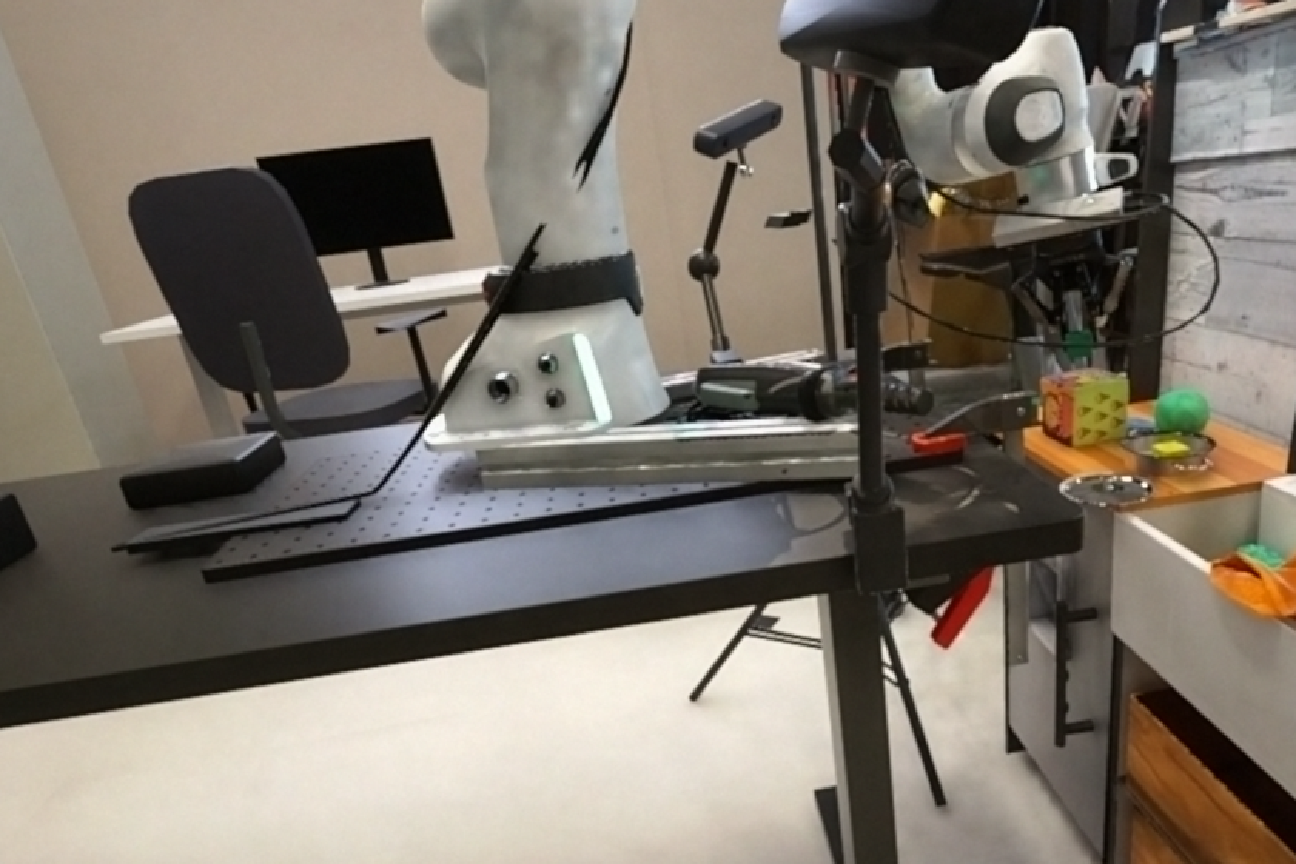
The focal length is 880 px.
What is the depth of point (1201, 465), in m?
0.978
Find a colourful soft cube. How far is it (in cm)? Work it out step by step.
Position in the image: (1085, 415)
Edge pixels: (1087, 368), (1101, 441)
Size in the image = sqrt((1101 - 1087)^2 + (441 - 368)^2) = 74 px
Actual size ≈ 10.0 cm
Distance from the camera = focal length * actual size / size in the image = 880 * 10.0 / 74 = 118.9 cm
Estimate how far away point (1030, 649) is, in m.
1.298
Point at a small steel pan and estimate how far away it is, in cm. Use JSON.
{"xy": [1162, 468], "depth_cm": 98.0}
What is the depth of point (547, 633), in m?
0.574
